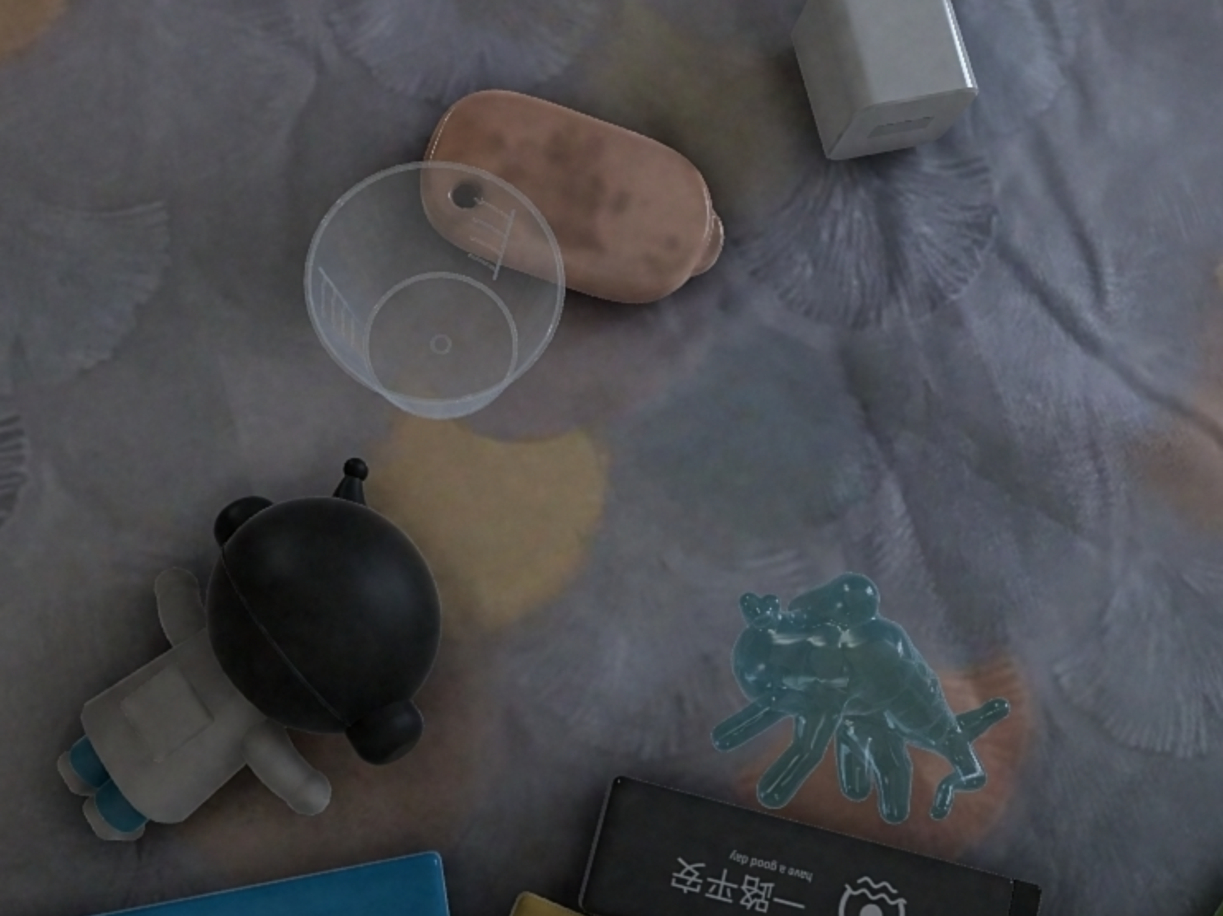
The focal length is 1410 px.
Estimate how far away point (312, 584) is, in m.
0.222
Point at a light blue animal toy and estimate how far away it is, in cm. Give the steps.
Position in the image: (828, 689)
Edges: (733, 674), (990, 728)
Size in pixels = sqrt((990 - 733)^2 + (728 - 674)^2) = 263 px
Real size ≈ 4.8 cm
Depth = focal length * real size / size in pixels = 1410 * 4.8 / 263 = 25.7 cm
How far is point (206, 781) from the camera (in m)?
0.232
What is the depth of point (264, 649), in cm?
22.1
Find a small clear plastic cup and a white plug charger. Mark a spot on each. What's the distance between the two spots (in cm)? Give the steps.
Small clear plastic cup: at (391, 264), depth ≈ 26.5 cm
White plug charger: at (857, 55), depth ≈ 26.8 cm
Gap across the image ≈ 9.7 cm
Depth gap = 26.8 - 26.5 = 0.3 cm
Straight-line distance = sqrt(gap across the image^2 + depth gap^2) = sqrt(9.7^2 + 0.3^2) = 9.7 cm
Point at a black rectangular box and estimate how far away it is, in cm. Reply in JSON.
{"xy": [935, 903], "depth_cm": 25.0}
